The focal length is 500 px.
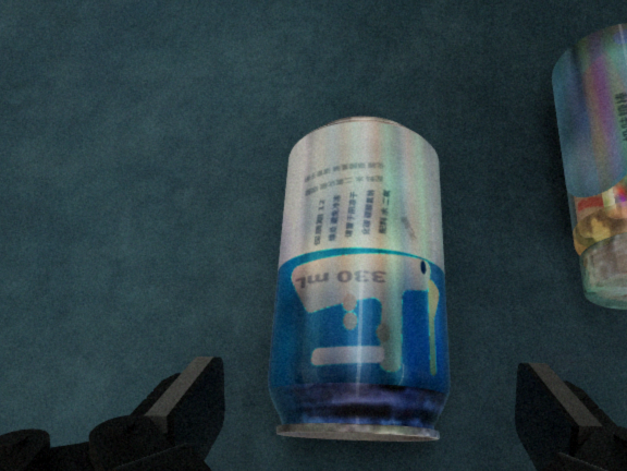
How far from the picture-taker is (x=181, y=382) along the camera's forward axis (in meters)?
0.127

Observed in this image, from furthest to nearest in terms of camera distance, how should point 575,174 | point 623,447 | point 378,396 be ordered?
point 575,174, point 378,396, point 623,447

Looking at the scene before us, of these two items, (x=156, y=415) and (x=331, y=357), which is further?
(x=331, y=357)

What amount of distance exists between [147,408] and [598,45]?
0.228 metres

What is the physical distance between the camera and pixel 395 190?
17.3cm

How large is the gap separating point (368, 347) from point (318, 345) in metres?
0.016

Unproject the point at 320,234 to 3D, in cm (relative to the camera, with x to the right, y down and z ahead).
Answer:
(0.3, 0.0, 16.9)

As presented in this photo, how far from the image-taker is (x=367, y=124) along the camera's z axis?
0.183 meters

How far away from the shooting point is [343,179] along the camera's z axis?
0.175 meters

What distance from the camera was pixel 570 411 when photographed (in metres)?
0.107

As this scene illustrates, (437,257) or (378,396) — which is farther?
(437,257)

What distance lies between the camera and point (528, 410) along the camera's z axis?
0.422 feet

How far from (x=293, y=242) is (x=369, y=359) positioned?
5.2 centimetres

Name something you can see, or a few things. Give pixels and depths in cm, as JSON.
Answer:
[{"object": "clear plastic jar", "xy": [614, 191], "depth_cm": 18.6}]

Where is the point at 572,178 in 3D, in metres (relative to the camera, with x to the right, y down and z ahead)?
(0.113, -0.025, 0.209)

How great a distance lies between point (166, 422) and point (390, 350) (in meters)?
0.068

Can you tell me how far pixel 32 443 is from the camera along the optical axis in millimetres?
100

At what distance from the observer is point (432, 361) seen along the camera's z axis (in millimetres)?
155
